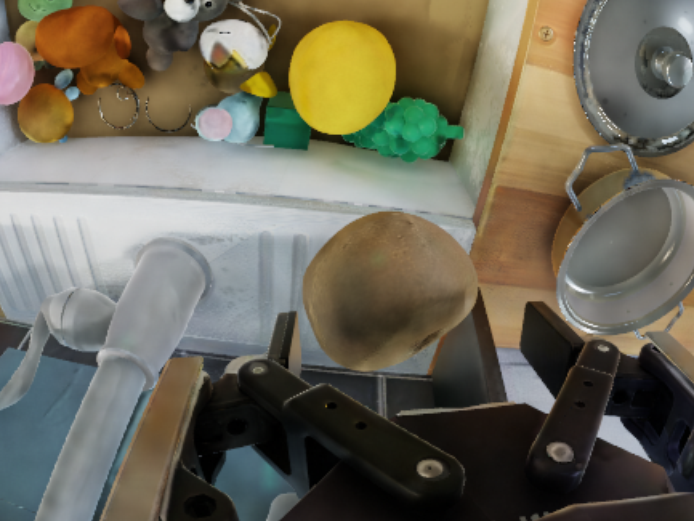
How far ahead of the fingertips, along the approach axis, is the yellow egg shaped toy seen at column 329, row 72? Tell me briefly.
=> It's 2.8 inches.
In the end effector's frame, what's the up/down move from the current aim to the point at column 125, row 44? Tell me briefly.
=> Should be 4.9 inches up.
How far are the tips of the gripper jaws from the small silver metal pan seen at column 638, row 262? Tell me briefly.
=> 6.3 inches from the fingertips.
Moving forward 0.9 inches along where it's aimed, does the hand stay short of the silver metal pot lid? Reply YES or NO.
=> NO
Based on this wrist cam shot, is the silver metal pot lid left of where the TCP is now? Reply YES or NO.
=> NO
Relative to the gripper, how far over to the left or right is the yellow egg shaped toy seen at column 329, row 72? Tell me briefly.
=> Roughly 1.3 inches left.
